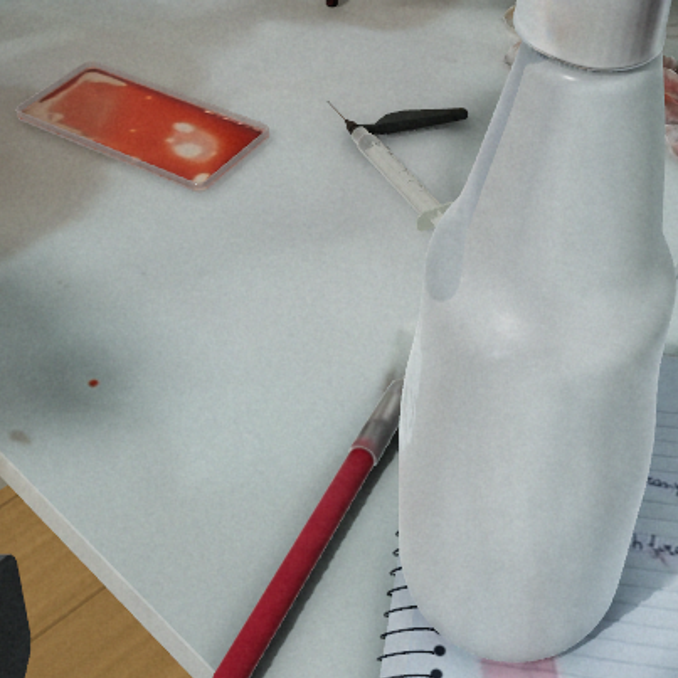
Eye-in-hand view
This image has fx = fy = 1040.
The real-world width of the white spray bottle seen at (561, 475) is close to six centimetres.
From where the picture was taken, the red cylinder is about thirty-six centimetres away.
